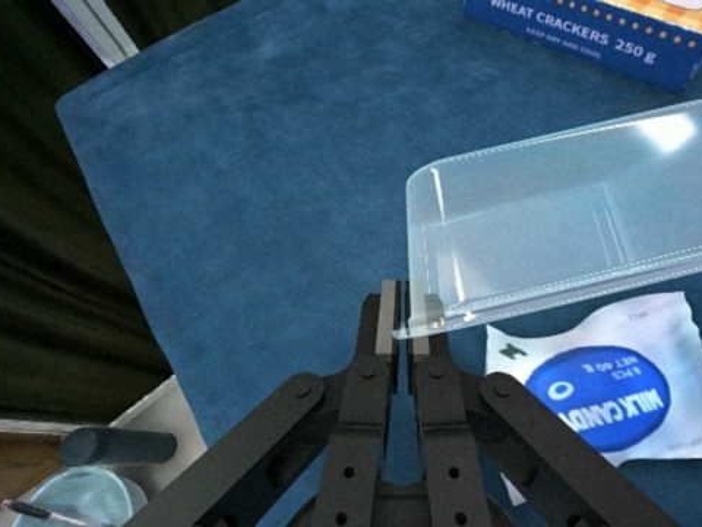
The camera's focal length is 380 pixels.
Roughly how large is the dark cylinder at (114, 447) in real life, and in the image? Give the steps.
Real span ≈ 23.8 cm
Edges: (59, 447), (176, 447)
Span in the image = 176 - 59 = 117 px
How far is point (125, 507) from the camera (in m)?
0.841
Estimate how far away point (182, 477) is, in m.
0.089
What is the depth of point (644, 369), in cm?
20.1
